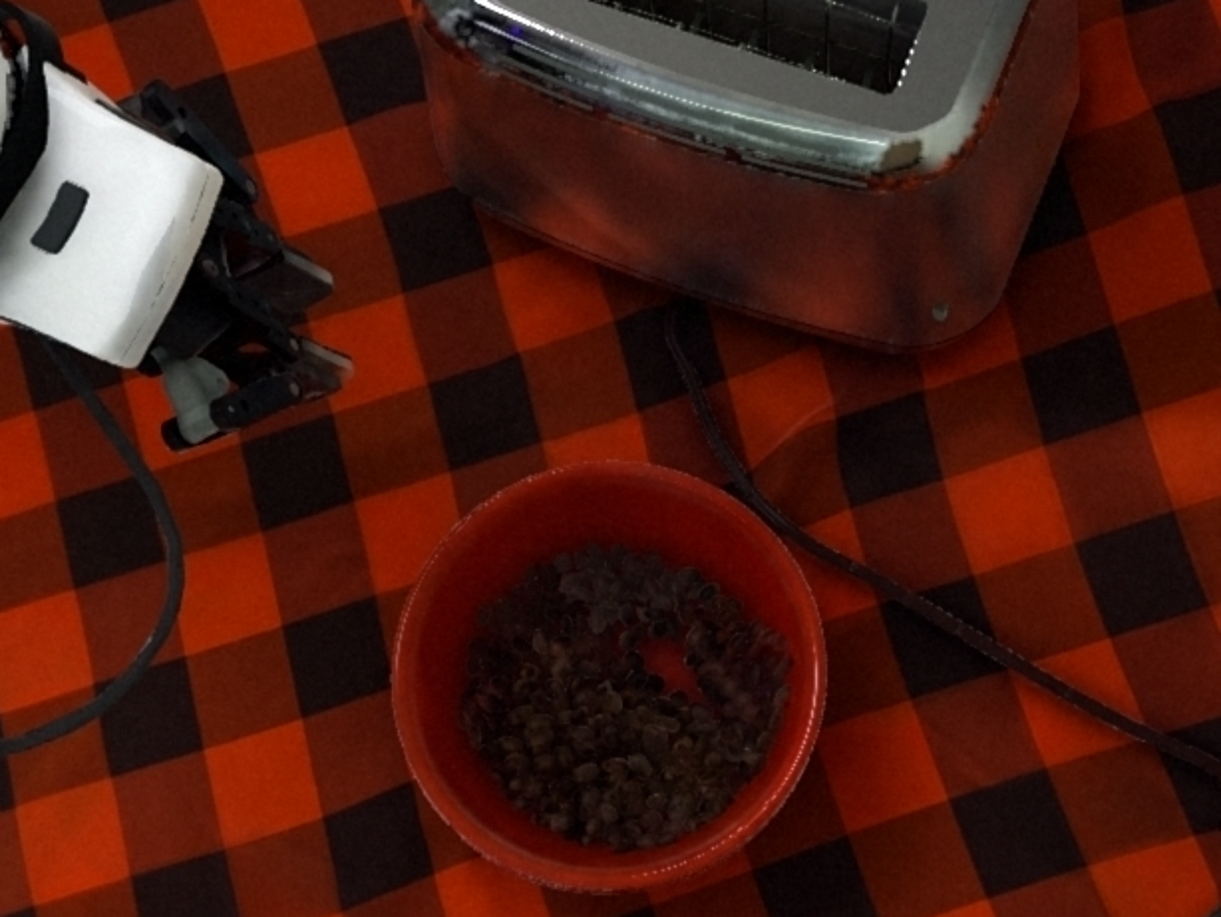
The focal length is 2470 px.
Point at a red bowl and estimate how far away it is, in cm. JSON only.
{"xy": [764, 591], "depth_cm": 92.8}
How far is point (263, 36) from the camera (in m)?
1.058
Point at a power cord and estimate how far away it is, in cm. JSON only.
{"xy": [925, 607], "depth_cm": 94.8}
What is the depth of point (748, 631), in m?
0.937
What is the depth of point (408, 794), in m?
0.969
